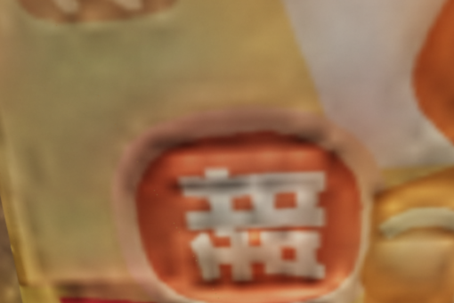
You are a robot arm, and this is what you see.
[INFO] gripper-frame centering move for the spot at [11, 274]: left: 1.9 inches, down: 0.4 inches
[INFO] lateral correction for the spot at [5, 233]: left
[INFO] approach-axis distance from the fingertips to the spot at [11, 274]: 0.8 inches
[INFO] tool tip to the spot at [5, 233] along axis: 1.1 inches
